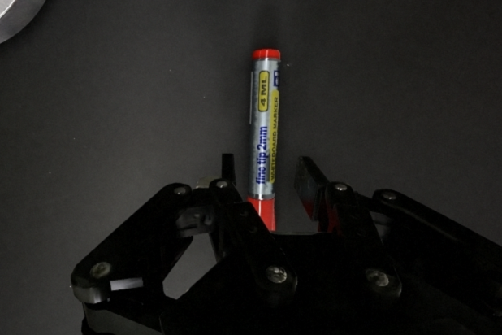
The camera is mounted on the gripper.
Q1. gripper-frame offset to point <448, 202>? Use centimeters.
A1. 13.3cm to the right, 3.1cm down, 1.4cm forward

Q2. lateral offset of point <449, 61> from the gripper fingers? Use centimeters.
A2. 12.3cm to the right

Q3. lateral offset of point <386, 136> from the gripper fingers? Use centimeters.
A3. 8.6cm to the right

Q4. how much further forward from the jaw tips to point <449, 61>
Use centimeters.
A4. 3.8cm

